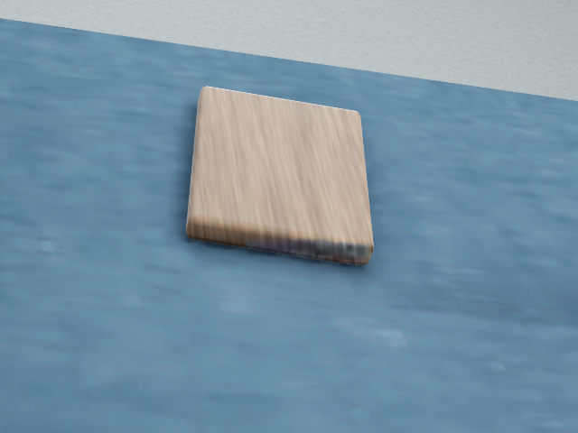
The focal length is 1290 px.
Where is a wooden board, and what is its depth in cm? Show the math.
Position in the image: (285, 155)
Endpoints: (192, 161), (367, 189)
Apparent size = sqrt((367 - 192)^2 + (189 - 161)^2) = 177 px
Real size: about 7.3 cm
Depth = focal length * real size / apparent size = 1290 * 7.3 / 177 = 53.2 cm
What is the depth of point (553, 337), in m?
0.494
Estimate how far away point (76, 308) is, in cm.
43.2
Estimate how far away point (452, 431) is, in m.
0.429
